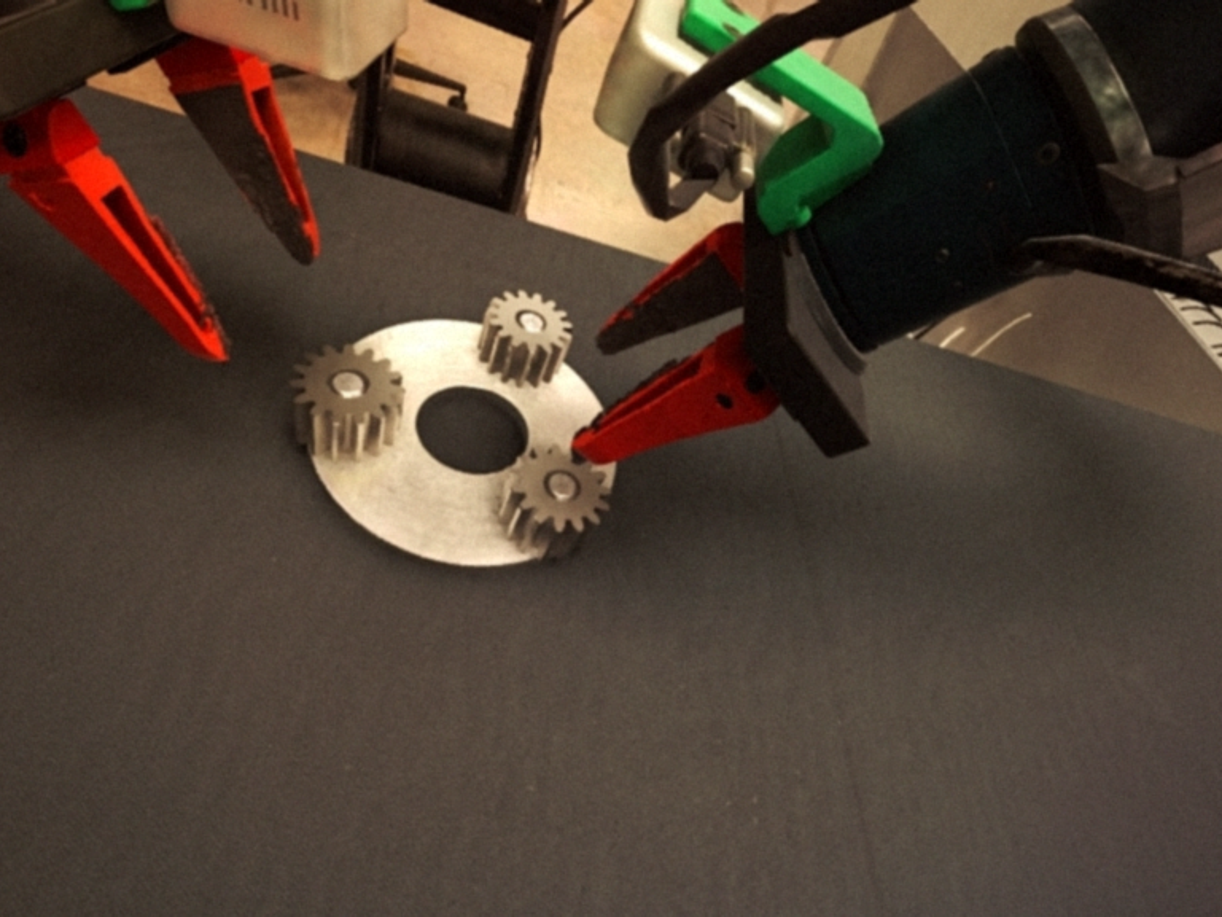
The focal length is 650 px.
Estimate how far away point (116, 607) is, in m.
0.211
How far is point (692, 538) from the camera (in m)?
0.309
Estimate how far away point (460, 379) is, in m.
0.307
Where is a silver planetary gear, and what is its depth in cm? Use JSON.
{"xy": [548, 355], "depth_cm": 30.2}
